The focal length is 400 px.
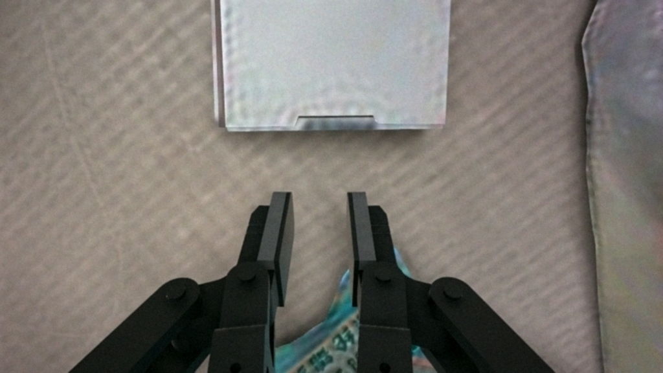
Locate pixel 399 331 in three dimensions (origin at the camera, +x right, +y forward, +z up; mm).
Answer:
(16, 95, -34)

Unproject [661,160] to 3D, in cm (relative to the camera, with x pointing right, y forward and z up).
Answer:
(13.0, 15.9, 1.0)

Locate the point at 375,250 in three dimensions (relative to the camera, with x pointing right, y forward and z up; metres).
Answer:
(0.014, 0.129, -0.021)

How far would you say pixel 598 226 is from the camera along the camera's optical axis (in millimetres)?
209

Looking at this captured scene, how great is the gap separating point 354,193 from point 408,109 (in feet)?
0.15

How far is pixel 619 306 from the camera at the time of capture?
0.20 meters

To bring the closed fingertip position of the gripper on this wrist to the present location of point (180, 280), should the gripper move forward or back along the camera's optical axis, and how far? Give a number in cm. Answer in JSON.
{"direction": "back", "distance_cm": 3.8}

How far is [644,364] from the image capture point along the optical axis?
0.642 ft

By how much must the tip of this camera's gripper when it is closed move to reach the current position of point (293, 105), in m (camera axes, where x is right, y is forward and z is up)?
(-0.011, 0.016, 0.047)

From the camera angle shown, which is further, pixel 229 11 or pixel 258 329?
pixel 229 11

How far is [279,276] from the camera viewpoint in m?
0.12

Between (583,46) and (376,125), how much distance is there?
114 millimetres

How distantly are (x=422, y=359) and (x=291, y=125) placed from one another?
0.14m

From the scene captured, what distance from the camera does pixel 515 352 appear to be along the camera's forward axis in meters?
0.10

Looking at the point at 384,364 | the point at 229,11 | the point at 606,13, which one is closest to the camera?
the point at 384,364

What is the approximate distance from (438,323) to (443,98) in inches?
3.73

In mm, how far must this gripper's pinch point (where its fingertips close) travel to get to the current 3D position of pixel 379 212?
23

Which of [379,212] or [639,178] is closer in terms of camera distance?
[379,212]

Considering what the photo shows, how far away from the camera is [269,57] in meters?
0.16

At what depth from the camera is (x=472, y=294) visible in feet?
0.36

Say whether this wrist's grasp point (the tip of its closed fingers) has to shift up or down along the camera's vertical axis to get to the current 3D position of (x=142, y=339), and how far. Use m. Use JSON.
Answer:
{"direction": "down", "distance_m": 0.024}

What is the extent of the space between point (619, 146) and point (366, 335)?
15.8 centimetres

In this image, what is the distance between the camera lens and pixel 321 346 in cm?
20.9

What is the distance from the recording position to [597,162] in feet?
0.66

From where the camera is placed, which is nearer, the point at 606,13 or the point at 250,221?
the point at 250,221

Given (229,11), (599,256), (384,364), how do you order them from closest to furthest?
(384,364)
(229,11)
(599,256)

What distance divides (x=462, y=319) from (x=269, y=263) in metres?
0.06
